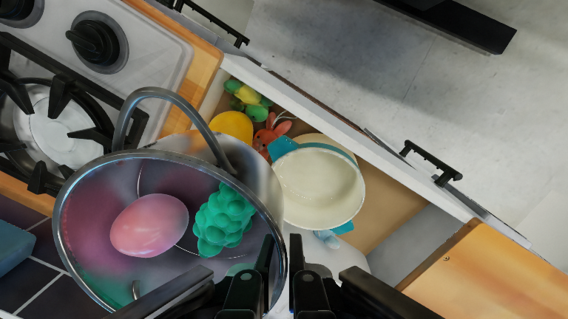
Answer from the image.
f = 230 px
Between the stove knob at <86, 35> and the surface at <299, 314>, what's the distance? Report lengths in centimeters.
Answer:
25.0cm.
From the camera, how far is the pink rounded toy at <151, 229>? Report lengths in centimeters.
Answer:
14.4cm.
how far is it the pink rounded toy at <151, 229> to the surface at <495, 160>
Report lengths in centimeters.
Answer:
106.2cm.
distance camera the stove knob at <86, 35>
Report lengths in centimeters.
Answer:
18.9cm.
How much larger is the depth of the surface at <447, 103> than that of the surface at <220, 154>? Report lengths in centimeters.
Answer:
65.2cm.
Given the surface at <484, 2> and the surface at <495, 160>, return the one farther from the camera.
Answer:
The surface at <495, 160>.
